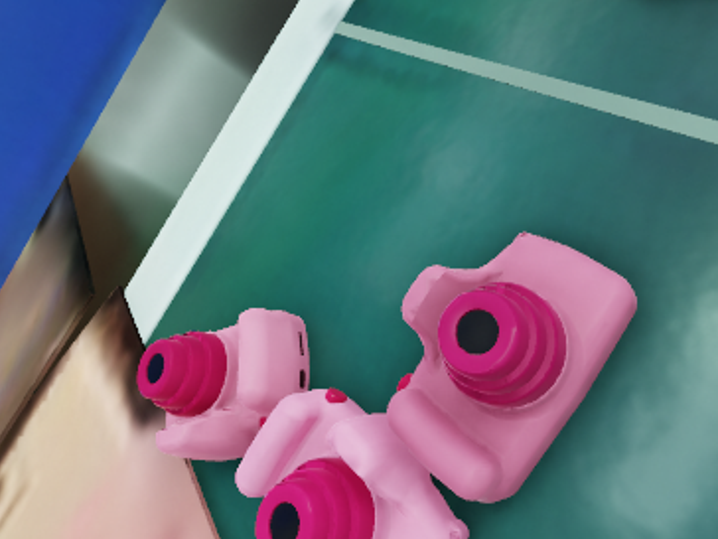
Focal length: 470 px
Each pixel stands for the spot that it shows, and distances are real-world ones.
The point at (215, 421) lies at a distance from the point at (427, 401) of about 3.7 inches.
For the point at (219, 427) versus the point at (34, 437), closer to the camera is the point at (219, 427).
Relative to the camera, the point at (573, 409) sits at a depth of 5.1 inches.
